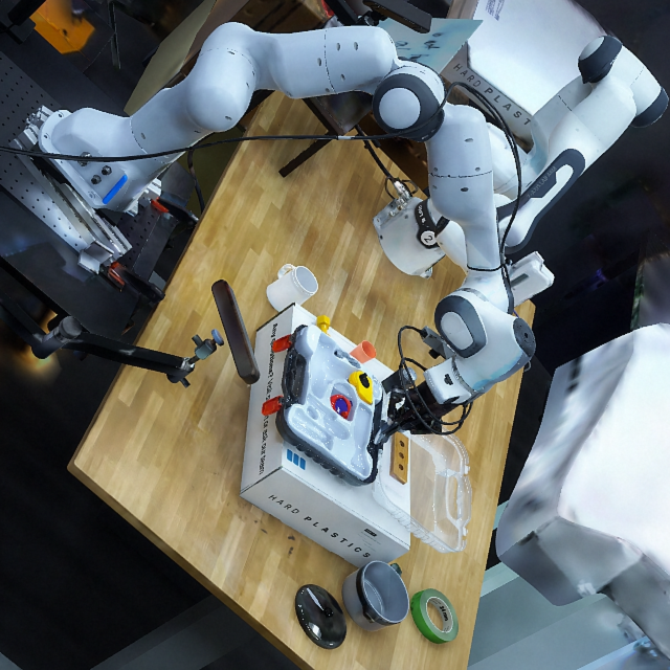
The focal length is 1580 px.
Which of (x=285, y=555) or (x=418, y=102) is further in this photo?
(x=285, y=555)

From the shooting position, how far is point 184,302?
3.023 metres

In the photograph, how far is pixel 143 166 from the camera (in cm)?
282.5

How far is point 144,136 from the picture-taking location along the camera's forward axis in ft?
9.154

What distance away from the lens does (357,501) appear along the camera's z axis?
289.9cm

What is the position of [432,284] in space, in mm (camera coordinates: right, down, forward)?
(232, -120, 3748)

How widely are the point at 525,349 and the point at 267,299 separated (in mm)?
694

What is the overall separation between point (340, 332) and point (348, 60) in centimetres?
84.9

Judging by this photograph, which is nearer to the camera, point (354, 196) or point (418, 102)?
point (418, 102)

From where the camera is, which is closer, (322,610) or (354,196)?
(322,610)

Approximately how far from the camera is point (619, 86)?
330.4cm

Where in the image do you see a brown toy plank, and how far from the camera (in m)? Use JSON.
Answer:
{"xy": [401, 445], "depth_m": 3.080}

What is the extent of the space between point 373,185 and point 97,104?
86.0 centimetres

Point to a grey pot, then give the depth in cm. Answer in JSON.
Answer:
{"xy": [365, 604], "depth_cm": 286.4}

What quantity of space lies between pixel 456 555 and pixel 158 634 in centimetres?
64.9

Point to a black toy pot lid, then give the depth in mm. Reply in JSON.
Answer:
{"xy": [316, 602], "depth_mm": 2829}

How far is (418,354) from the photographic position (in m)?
3.539

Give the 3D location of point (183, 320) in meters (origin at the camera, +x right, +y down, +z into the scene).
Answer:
(-0.286, -0.027, 2.991)

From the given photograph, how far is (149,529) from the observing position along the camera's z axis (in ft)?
8.667

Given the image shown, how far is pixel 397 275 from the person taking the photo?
11.970 feet

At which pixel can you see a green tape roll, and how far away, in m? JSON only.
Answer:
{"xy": [442, 604], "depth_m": 3.092}

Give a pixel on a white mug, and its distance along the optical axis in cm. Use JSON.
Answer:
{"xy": [281, 297], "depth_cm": 320.9}
